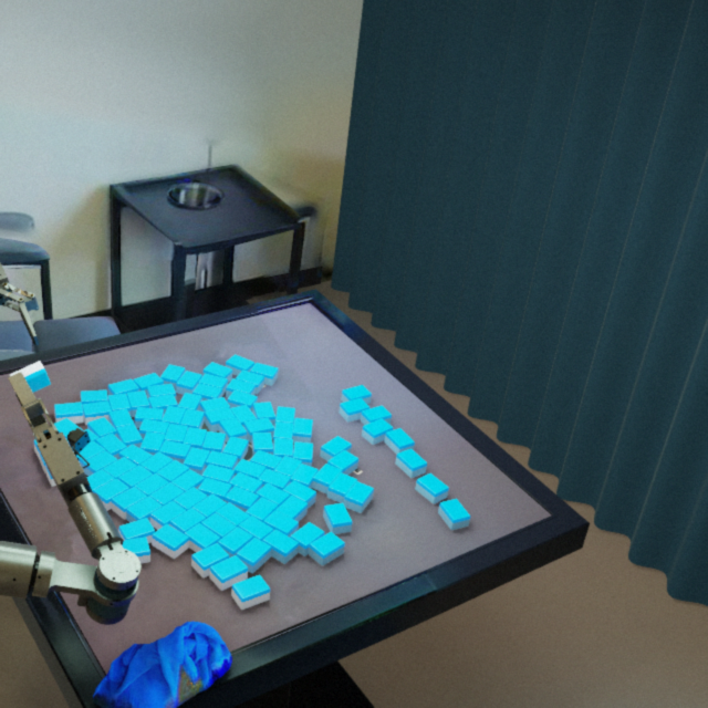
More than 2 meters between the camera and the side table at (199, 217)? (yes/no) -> yes
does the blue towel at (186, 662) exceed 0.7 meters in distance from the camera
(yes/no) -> yes
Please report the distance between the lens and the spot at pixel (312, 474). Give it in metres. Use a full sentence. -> In camera coordinates, the spot at pixel (312, 474) has a depth of 1.9 meters.
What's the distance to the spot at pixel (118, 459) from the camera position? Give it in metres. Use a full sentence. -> The photo places the spot at pixel (118, 459) at a depth of 1.9 meters.
